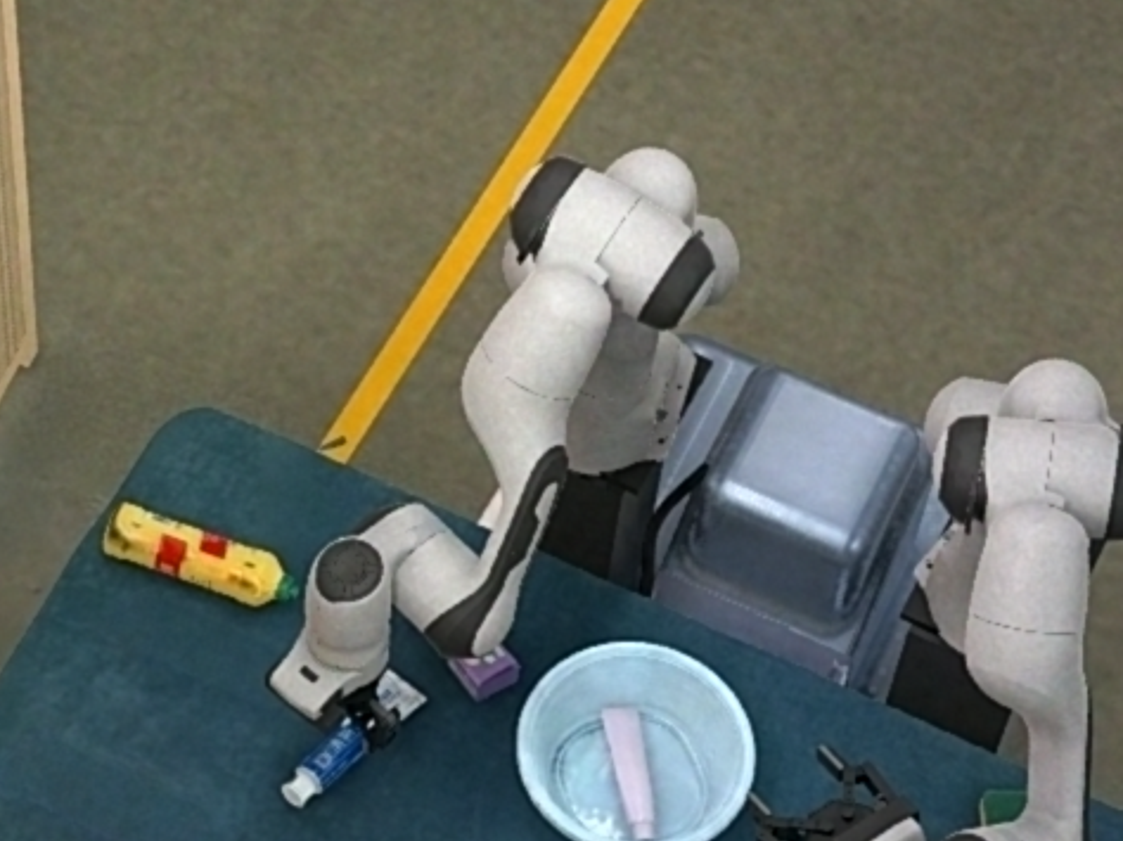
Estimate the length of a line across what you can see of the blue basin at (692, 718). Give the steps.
Actual size ≈ 25.9 cm
Edge pixels: (516, 750), (755, 750)
Size in the image = 755 − 516 = 239 px
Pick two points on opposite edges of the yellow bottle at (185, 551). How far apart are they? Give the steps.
Actual size ≈ 20.1 cm
Edge pixels: (109, 525), (277, 584)
Size in the image = √((277 − 109)² + (584 − 525)²) = 178 px
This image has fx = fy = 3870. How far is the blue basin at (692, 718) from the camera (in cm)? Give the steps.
Depth = focal length × actual size ÷ size in the image = 3870 × 25.9 ÷ 239 = 419.4 cm
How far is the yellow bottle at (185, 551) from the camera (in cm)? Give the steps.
Depth = focal length × actual size ÷ size in the image = 3870 × 20.1 ÷ 178 = 437.0 cm
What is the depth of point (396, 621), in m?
4.358
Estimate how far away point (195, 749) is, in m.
4.259
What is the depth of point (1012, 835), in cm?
375.5
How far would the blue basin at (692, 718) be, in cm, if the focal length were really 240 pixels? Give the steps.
Depth = focal length × actual size ÷ size in the image = 240 × 25.9 ÷ 239 = 26.0 cm
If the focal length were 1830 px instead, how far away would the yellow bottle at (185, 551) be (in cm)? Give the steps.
Depth = focal length × actual size ÷ size in the image = 1830 × 20.1 ÷ 178 = 206.6 cm
